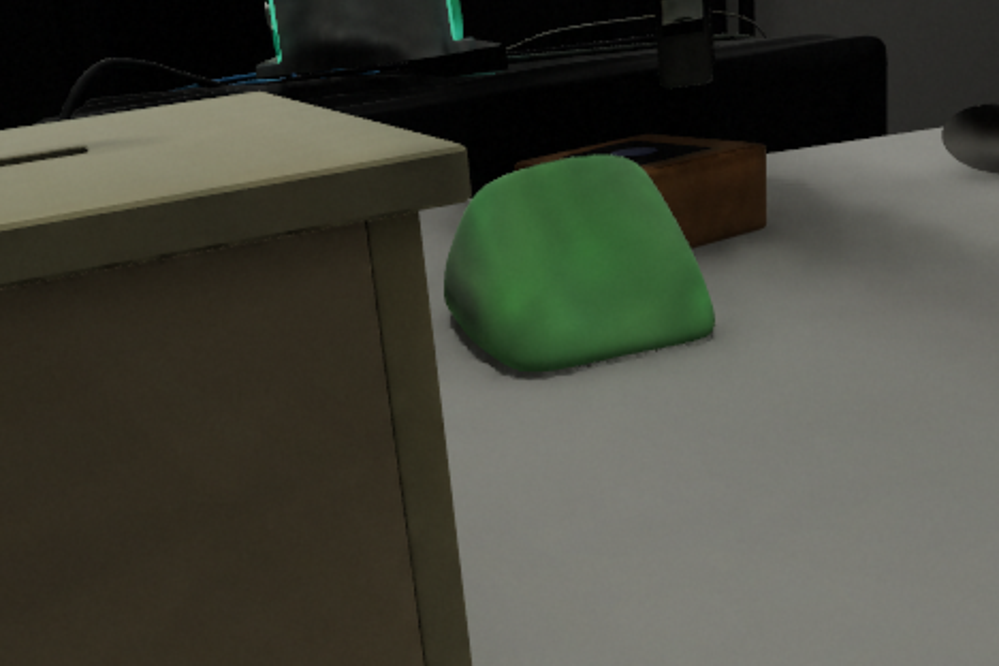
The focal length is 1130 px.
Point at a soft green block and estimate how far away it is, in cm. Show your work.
Location: (571, 263)
Edge pixels: (444, 288), (685, 238)
Apparent size = sqrt((685 - 444)^2 + (288 - 238)^2) = 246 px
True size ≈ 9.1 cm
Depth = focal length * true size / apparent size = 1130 * 9.1 / 246 = 41.8 cm
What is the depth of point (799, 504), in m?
0.277
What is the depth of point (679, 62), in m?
0.484
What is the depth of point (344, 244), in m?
0.157
